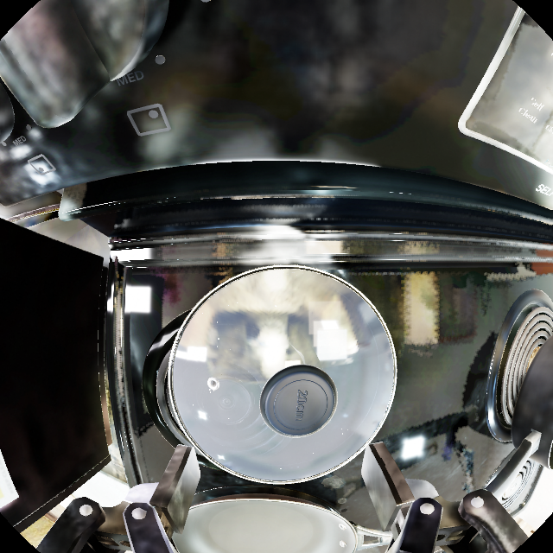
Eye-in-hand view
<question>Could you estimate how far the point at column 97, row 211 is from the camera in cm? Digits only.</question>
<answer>15.7</answer>
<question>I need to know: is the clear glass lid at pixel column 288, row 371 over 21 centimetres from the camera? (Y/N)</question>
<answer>N.</answer>
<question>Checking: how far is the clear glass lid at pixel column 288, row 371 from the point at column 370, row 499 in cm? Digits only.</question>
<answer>25.0</answer>
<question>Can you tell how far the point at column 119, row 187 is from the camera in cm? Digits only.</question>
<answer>15.6</answer>
